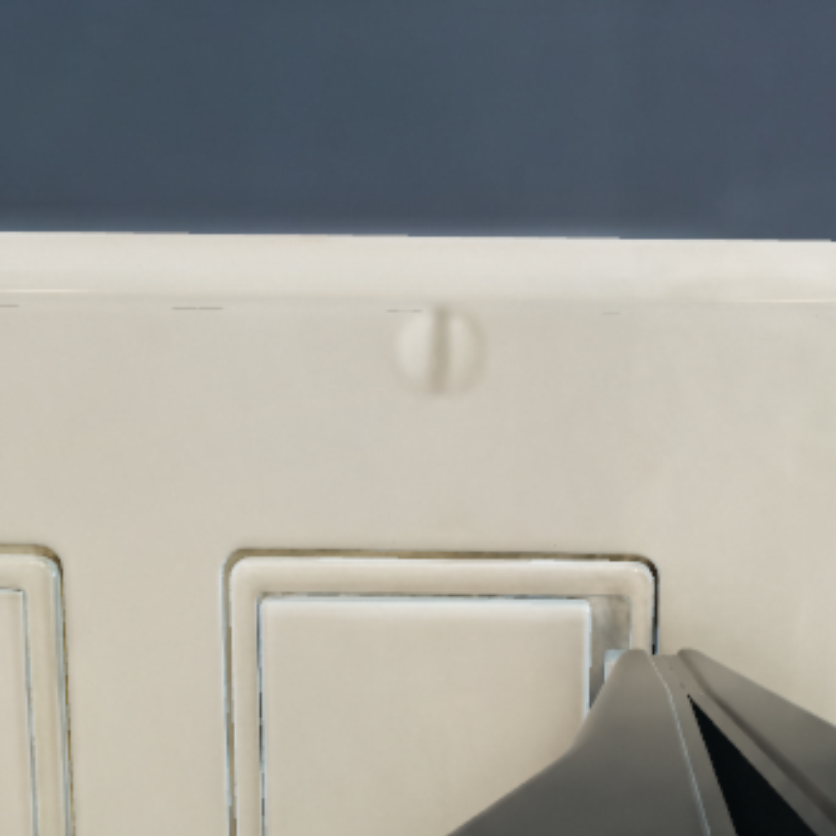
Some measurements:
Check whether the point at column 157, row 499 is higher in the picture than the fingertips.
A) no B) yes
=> B) yes
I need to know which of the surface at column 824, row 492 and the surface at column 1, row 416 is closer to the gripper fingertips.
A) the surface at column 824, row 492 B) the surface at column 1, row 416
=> A) the surface at column 824, row 492
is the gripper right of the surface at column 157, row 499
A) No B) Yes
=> B) Yes
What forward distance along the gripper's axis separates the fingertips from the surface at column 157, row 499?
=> 0.5 in
